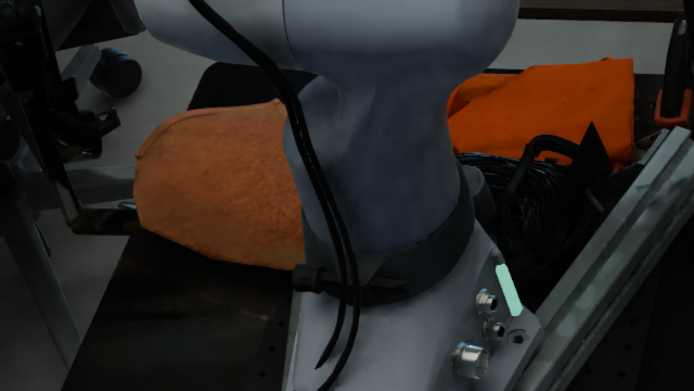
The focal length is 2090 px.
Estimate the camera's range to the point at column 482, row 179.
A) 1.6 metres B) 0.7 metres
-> A
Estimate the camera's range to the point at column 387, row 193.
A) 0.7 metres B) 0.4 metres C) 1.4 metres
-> C
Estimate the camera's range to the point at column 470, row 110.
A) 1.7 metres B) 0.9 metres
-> A
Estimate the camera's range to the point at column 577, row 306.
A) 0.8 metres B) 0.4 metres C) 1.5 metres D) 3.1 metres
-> C
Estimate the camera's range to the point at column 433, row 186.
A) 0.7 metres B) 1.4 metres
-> B
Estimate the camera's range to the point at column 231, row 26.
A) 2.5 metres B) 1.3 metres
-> B
